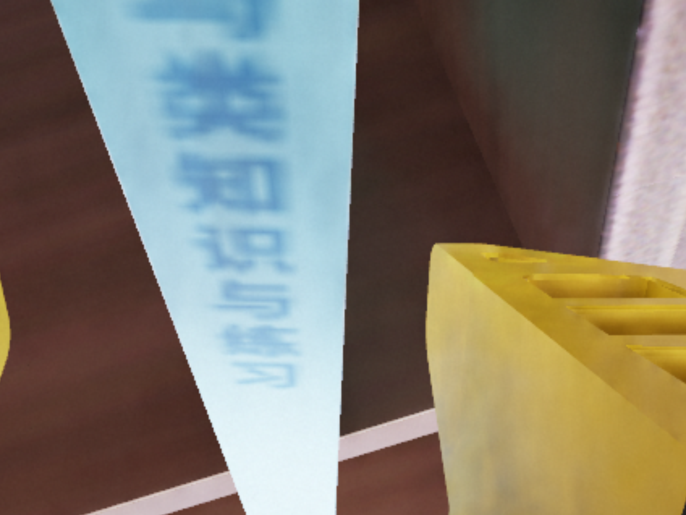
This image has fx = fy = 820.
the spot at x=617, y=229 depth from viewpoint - 16 cm
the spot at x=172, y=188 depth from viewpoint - 7 cm
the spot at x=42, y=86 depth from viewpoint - 31 cm
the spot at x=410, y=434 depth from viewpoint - 24 cm
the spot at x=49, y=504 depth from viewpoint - 23 cm
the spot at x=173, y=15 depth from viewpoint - 5 cm
